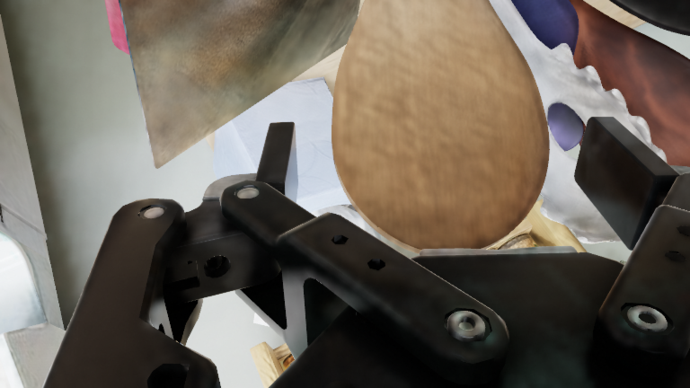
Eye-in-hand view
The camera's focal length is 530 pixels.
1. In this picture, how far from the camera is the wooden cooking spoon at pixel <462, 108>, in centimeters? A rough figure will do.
16 cm or so.
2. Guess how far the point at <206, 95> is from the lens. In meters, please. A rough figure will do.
Roughly 0.17 m from the viewpoint.
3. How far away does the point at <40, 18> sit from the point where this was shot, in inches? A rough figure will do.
Its depth is about 35 in.
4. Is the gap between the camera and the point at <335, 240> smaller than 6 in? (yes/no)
Yes.
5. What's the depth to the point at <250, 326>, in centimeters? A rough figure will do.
I'd estimate 61 cm.
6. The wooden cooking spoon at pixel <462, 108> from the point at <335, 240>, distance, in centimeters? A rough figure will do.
I get 9 cm.
